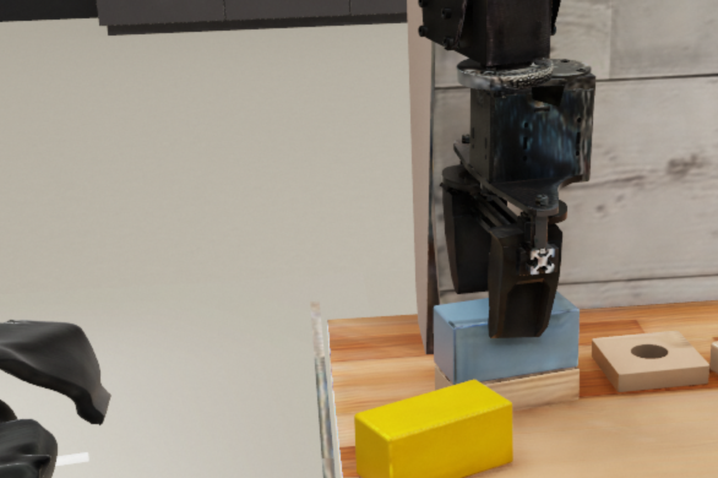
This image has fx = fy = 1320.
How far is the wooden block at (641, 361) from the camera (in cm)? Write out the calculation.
Physical span ≈ 4.9 cm
Edges: (598, 366), (701, 356)
Apparent span = sqrt((701 - 598)^2 + (366 - 356)^2) = 103 px
Depth = focal length * physical span / apparent span = 1320 * 4.9 / 103 = 62.8 cm
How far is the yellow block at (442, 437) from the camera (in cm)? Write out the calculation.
Physical span ≈ 6.6 cm
Edges: (356, 462), (512, 417)
Apparent span = sqrt((512 - 356)^2 + (462 - 417)^2) = 162 px
Depth = focal length * physical span / apparent span = 1320 * 6.6 / 162 = 53.8 cm
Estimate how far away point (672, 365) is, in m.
0.614
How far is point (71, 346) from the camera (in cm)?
60.3
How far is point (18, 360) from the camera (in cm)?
56.7
